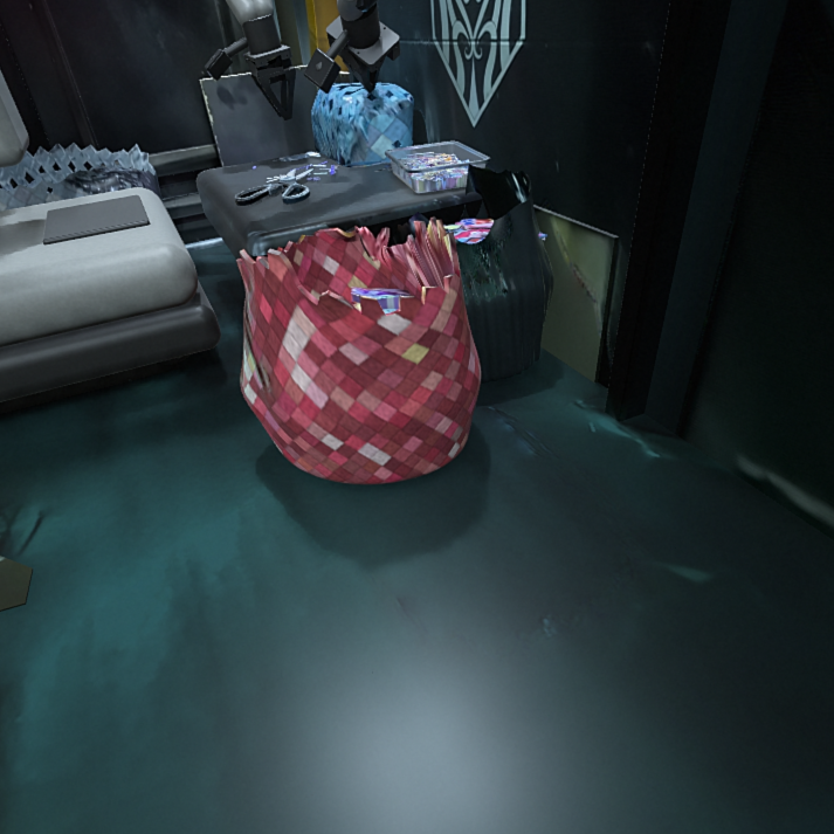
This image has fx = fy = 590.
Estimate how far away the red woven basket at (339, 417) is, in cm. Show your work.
Actual size ≈ 25.4 cm
Edge pixels: (241, 369), (473, 342)
Apparent size = √((473 - 241)² + (369 - 342)²) = 234 px
Distance from the camera = focal length × actual size / apparent size = 590 × 25.4 / 234 = 64.0 cm
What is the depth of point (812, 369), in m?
0.533
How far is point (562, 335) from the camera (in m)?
0.858
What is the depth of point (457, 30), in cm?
86.4
